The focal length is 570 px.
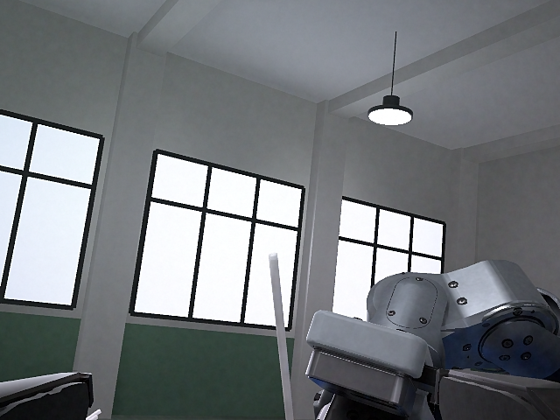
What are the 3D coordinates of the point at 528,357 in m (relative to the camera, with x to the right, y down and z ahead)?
(0.143, 0.085, 0.330)

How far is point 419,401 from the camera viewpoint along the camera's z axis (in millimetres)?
268

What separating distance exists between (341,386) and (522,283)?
0.158 metres

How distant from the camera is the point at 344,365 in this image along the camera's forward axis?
0.763ft

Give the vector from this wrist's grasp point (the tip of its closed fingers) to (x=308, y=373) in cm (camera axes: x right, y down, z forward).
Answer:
(1.3, 3.9, 14.3)

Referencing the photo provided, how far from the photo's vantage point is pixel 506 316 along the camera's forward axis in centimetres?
32.0

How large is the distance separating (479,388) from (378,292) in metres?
0.273

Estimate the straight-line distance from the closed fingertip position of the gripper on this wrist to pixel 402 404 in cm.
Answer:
14.7

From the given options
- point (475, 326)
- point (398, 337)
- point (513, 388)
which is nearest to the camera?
point (513, 388)

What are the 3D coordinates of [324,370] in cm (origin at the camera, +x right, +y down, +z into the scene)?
(1.8, 6.6, 23.4)

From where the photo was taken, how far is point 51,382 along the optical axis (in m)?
0.079

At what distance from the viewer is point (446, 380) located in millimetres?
87

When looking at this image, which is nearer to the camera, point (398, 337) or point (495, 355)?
point (398, 337)

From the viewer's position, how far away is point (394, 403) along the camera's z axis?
22.2 cm

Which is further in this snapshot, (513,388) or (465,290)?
(465,290)

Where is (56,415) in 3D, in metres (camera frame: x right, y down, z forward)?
(-0.030, 0.027, 0.077)

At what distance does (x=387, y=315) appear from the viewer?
318mm

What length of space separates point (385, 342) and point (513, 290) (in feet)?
0.438

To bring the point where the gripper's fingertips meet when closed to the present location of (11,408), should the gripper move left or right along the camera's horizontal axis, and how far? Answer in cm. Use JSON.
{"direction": "left", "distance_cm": 2.9}

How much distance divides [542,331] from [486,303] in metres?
0.036

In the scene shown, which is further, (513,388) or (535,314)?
(535,314)

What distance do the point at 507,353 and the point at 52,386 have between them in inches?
11.87

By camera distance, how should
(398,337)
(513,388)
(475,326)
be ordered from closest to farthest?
(513,388), (398,337), (475,326)

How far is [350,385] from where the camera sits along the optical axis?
0.228 metres

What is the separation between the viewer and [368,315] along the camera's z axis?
0.335 metres

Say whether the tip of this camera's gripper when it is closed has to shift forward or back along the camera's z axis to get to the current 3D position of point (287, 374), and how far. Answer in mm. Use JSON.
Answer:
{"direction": "forward", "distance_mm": 72}

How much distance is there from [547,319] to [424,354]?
0.447 ft
